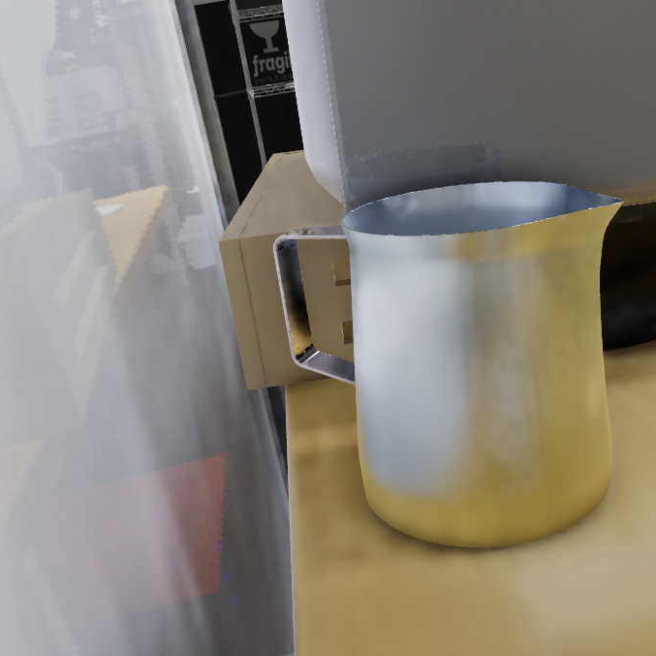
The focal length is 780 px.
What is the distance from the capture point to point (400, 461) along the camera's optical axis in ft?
0.682

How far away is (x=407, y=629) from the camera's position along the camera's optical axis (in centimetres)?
18.1

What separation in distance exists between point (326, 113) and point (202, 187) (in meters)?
0.476

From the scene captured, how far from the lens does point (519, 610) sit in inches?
7.11

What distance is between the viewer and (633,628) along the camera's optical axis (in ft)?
0.555

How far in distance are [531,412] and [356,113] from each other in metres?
0.114

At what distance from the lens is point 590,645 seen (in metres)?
0.167

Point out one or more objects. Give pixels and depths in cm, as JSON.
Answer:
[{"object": "small steel pitcher", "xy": [474, 267], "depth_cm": 18.4}]

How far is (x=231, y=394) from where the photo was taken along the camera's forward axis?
1.943 ft

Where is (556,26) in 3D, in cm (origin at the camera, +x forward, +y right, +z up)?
(24.2, 7.2, 9.5)

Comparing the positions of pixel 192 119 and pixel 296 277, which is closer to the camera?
pixel 296 277

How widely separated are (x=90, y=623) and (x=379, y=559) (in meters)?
0.073

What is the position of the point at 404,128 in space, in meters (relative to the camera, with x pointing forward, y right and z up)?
(0.251, 0.025, 0.065)

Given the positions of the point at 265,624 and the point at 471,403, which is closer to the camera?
the point at 471,403

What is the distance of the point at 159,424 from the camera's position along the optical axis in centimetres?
31.1

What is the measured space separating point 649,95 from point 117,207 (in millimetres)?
206

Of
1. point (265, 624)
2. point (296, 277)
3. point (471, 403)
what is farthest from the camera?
point (265, 624)

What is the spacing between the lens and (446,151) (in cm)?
25.4
